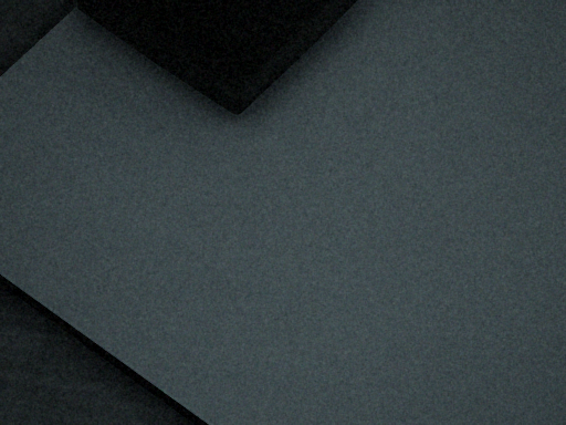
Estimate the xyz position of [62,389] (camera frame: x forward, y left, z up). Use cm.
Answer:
(53.1, 5.7, -4.5)

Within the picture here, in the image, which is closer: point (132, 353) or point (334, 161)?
point (132, 353)

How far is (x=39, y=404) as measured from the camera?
1.734 ft

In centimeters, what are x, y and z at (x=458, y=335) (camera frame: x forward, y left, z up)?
(53.8, -4.5, -3.2)

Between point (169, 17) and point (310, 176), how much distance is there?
0.193 feet

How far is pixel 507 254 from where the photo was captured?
0.55 metres

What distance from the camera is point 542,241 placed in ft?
1.82

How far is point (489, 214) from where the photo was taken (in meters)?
0.56

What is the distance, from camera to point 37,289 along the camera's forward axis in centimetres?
54.0

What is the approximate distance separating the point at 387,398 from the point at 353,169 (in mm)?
71

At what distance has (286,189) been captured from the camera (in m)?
0.56

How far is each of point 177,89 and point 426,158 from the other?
0.236 ft

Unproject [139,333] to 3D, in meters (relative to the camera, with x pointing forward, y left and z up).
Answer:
(0.534, 0.037, -0.031)

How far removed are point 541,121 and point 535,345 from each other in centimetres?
7.2

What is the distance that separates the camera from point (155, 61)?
57.9 centimetres

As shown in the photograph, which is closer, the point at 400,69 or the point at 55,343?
the point at 55,343

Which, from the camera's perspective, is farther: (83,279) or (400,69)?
(400,69)

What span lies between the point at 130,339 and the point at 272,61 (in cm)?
9.0

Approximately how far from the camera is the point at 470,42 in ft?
1.94

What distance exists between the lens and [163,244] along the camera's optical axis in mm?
549

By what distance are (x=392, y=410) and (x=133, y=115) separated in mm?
113
